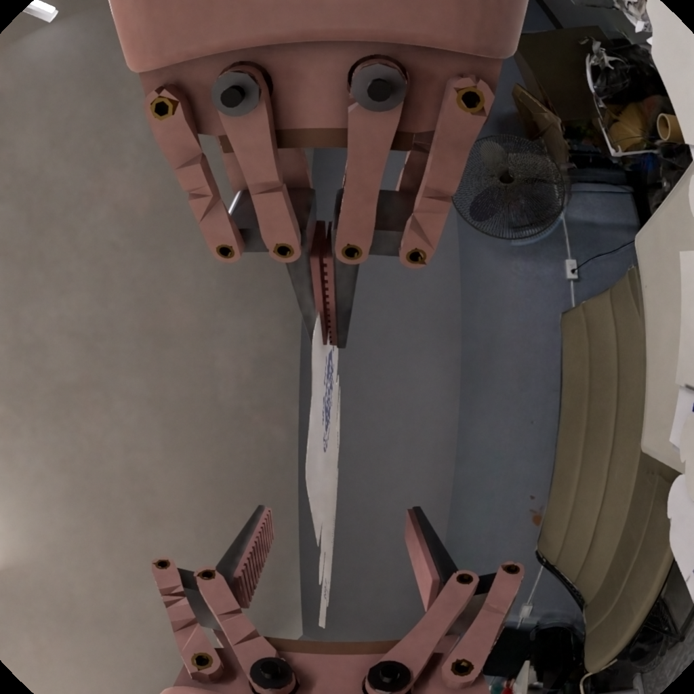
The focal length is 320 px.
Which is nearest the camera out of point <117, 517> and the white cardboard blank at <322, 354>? The white cardboard blank at <322, 354>
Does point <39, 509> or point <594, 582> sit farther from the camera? Point <594, 582>
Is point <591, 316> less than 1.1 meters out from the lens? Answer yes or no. No
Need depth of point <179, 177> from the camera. 0.066 meters
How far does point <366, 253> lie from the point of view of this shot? 0.088 meters
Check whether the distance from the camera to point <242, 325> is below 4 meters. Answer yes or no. Yes
